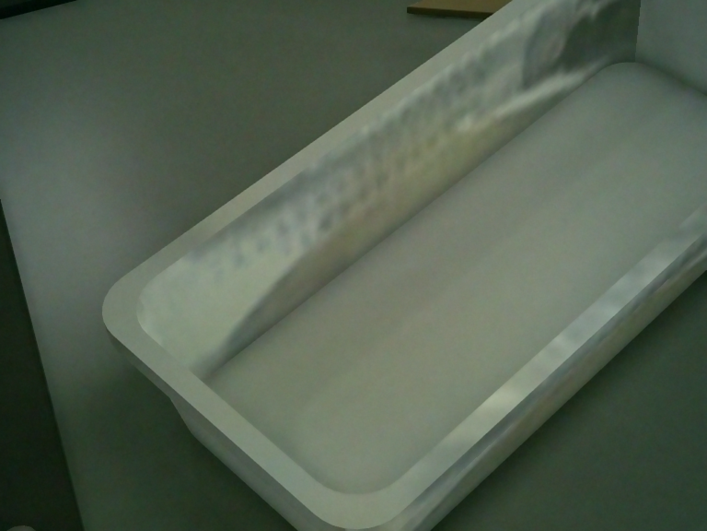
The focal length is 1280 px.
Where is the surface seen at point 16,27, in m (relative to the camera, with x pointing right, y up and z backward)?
(-0.112, 0.079, -0.427)

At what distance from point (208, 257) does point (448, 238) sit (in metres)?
0.076

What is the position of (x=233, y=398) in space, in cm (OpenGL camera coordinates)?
(-3.0, -3.3, -32.0)

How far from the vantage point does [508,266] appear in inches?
13.55

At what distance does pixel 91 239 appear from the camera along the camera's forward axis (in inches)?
14.29

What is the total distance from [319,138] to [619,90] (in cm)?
11.2

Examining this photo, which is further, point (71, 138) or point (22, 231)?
point (71, 138)

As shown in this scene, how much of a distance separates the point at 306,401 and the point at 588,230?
94mm

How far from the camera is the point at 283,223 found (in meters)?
0.320

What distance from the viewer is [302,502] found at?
10.05 inches

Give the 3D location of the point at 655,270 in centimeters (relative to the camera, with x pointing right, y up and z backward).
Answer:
(6.8, -0.1, -29.0)

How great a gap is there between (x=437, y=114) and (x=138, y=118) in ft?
0.335

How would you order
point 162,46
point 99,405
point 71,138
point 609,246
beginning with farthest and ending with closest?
point 162,46 > point 71,138 > point 609,246 > point 99,405

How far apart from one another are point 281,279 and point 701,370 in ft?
0.357

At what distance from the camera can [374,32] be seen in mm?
417

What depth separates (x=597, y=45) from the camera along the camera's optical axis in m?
0.387

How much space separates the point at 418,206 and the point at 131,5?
13.9 centimetres

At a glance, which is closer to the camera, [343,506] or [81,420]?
[343,506]

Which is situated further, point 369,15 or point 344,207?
point 369,15

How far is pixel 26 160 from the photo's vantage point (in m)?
0.385

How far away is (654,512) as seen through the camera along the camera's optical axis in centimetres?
29.8

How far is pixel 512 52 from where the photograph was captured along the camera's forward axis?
0.357 m

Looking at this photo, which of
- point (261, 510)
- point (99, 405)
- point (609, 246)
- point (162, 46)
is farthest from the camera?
point (162, 46)
